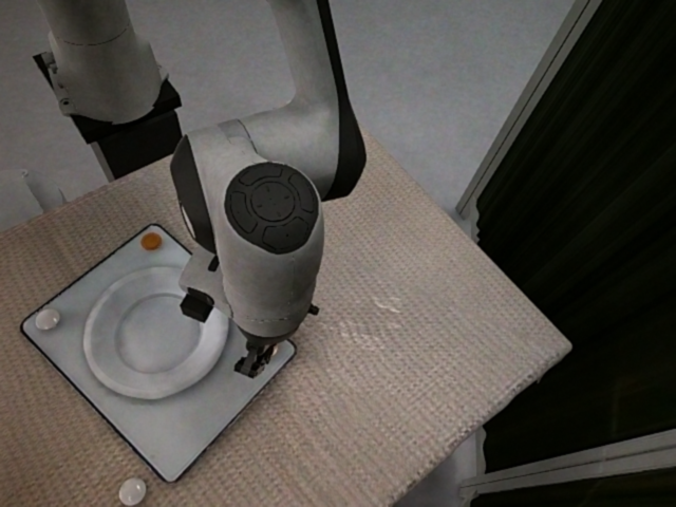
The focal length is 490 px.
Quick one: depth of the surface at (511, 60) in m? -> 2.13
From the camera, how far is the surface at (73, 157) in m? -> 1.64
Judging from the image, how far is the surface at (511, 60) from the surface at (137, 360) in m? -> 2.06
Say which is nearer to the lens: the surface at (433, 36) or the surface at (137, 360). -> surface at (137, 360)
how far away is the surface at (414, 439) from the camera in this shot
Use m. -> 0.64
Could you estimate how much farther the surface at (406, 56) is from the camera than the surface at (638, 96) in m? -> 1.26
